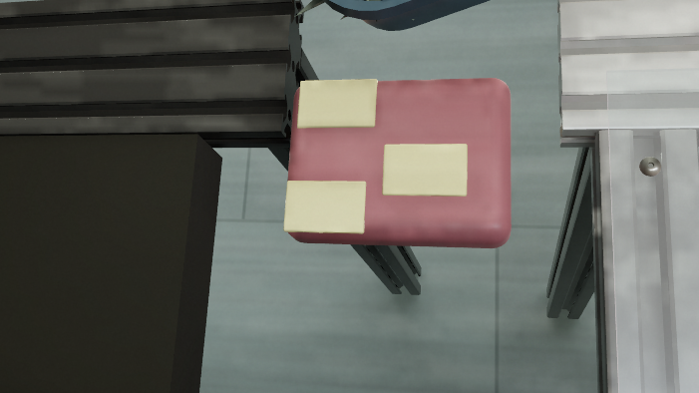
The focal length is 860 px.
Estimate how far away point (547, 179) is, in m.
1.17
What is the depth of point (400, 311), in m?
1.17
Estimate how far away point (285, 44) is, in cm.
48.2
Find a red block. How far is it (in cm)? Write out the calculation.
Pixel: (408, 190)
Edge pixels: (289, 163), (510, 163)
Size in the image = 510 - 289 = 221 px
Real size ≈ 10.7 cm
Depth = focal length · real size / size in the image = 860 · 10.7 / 221 = 41.6 cm
